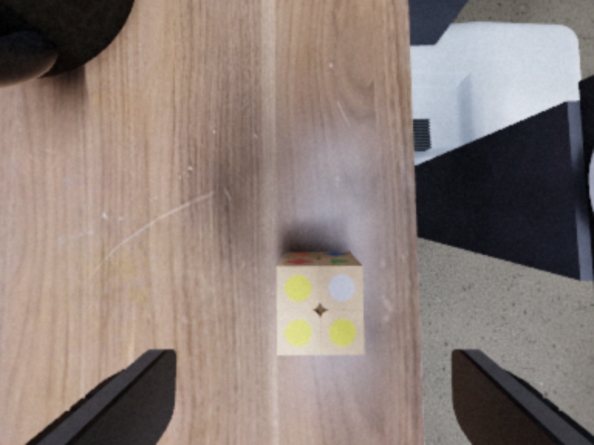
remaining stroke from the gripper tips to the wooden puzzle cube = 60 millimeters
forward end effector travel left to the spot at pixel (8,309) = 110 millimeters
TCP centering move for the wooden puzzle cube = right: 10 millimeters, then up: 6 millimeters
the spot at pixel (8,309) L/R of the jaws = left
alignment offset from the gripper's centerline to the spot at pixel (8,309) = left: 229 millimeters, then down: 23 millimeters
